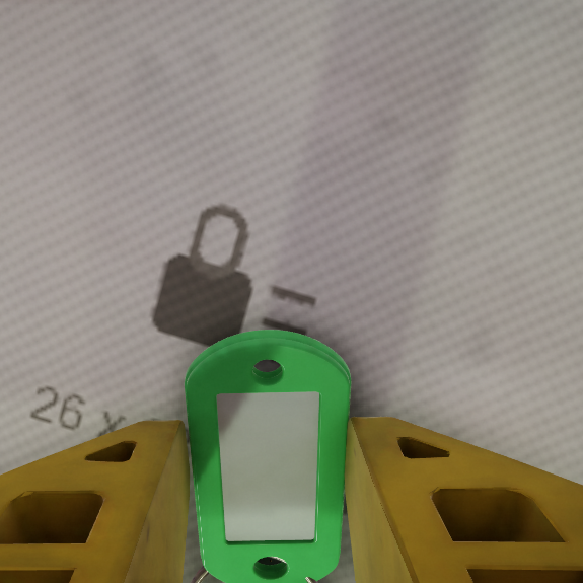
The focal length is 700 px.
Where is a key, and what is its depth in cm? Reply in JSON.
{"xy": [244, 494], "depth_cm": 10.2}
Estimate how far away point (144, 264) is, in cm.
11.2
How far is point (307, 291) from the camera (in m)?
0.11
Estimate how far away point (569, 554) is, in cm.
6.1
